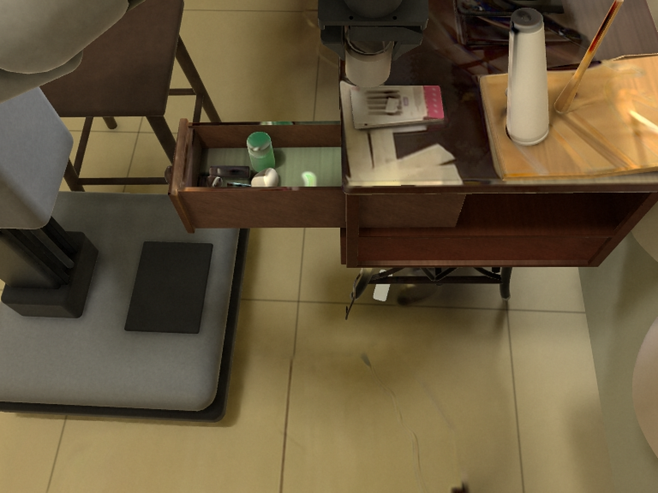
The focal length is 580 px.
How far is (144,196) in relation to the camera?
4.243 feet

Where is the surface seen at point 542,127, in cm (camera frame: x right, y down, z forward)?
(22.8, -12.8, 61.9)

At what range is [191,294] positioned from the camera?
116.9 cm

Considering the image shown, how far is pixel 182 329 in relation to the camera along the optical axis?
3.727 ft

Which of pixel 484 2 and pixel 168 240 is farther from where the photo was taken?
pixel 168 240

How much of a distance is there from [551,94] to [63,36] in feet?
1.761

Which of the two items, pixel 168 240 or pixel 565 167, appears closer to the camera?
pixel 565 167

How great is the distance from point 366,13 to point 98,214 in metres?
0.929

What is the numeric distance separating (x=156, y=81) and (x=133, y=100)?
0.061 meters

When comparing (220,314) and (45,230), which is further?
(220,314)

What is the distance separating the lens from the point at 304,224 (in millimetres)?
750

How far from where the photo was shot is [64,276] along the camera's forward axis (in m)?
1.084

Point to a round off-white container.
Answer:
(361, 72)

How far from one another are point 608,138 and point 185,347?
827 millimetres

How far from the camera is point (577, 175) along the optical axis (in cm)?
61.7

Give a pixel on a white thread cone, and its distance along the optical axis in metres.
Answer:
[524, 110], 0.596 metres

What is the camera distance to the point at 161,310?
115.5 cm

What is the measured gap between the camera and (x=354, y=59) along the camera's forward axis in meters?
0.618

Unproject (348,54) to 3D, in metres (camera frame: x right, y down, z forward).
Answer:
(0.021, -0.207, 0.622)
